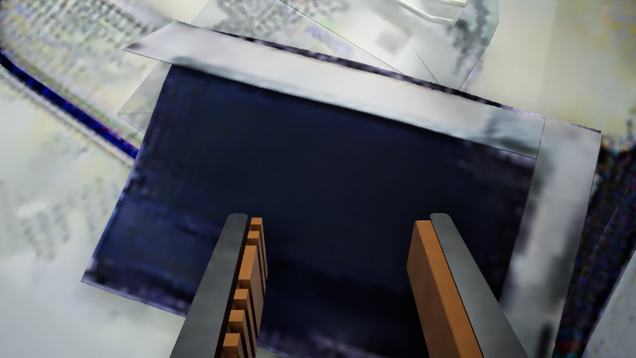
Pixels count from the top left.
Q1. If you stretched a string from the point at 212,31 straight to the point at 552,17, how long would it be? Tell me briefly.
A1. approx 3.6 inches

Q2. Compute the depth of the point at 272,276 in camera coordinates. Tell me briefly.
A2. Somewhere near 3.5 inches.

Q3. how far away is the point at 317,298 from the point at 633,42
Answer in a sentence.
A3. The distance is about 4.2 inches.

